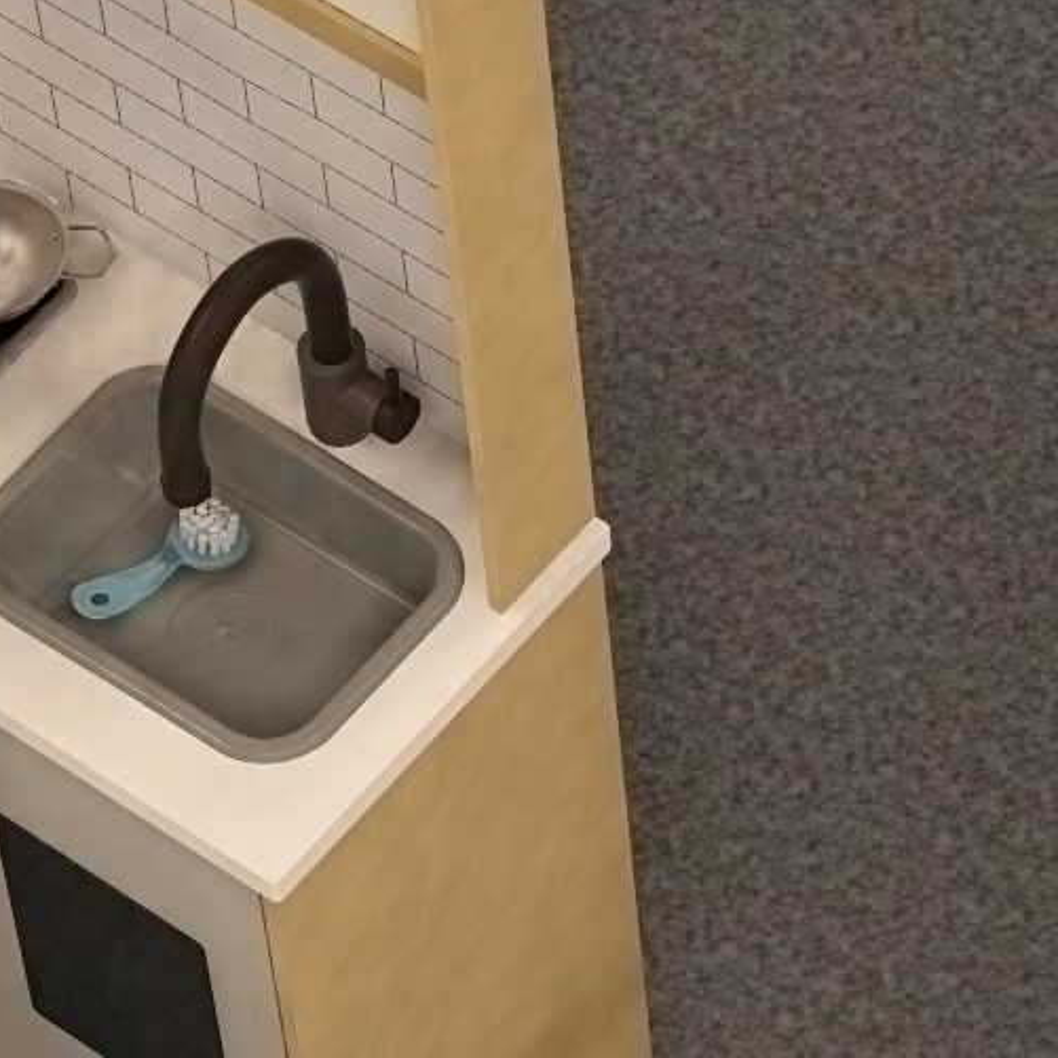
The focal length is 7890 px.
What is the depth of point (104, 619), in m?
4.25
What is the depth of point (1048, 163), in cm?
509.5
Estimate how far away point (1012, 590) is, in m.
4.89
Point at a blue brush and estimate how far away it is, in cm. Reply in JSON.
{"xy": [210, 545], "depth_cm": 425.5}
